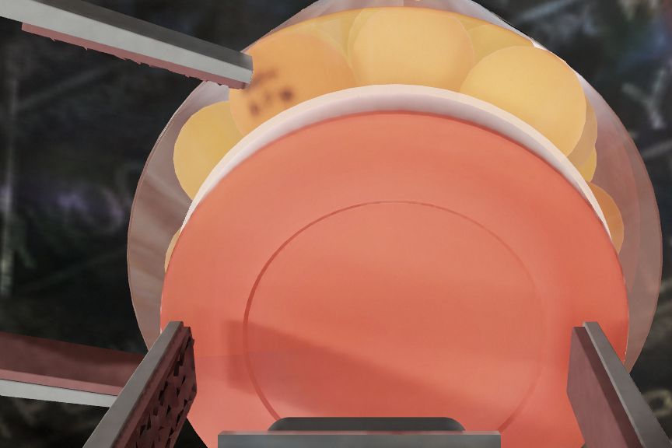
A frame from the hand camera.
Pixel (663, 20) is positioned to the gripper's right.
You point straight at pixel (47, 390) after moving 97 mm to the left and 23 mm down.
You point straight at pixel (21, 427) after moving 226 mm to the left and 180 mm down.
Moving straight along its axis, the tool tip reaches the level of pixel (663, 20) after 230 mm.
In the camera picture, the vertical way to aim at pixel (663, 20) is up.
